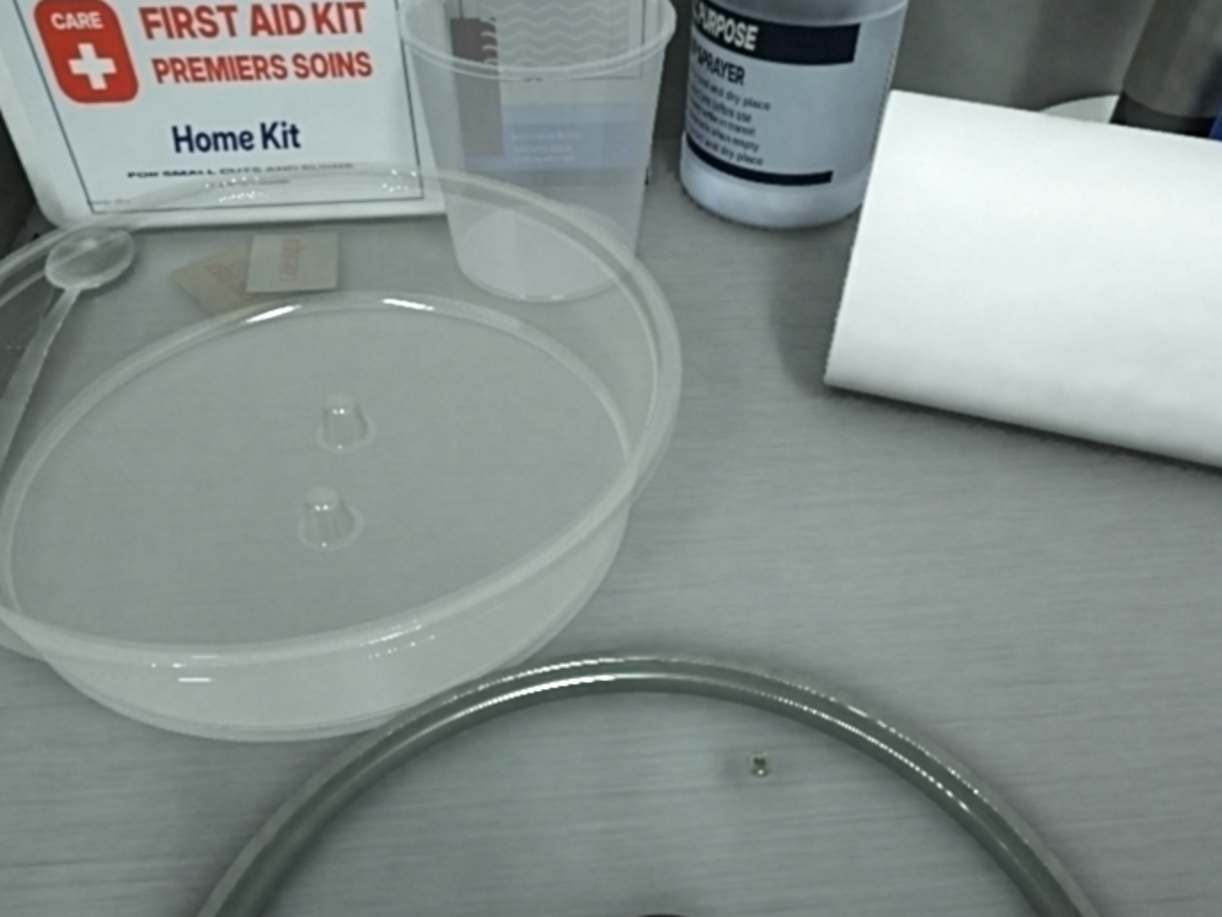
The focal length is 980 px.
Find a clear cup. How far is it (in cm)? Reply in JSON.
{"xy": [539, 64], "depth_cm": 46.6}
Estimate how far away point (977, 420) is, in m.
0.407
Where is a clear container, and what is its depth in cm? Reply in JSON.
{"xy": [171, 402], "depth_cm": 40.2}
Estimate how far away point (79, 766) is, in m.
0.296
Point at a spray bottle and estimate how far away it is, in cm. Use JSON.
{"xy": [812, 86], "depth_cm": 44.5}
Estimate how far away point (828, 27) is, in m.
0.427
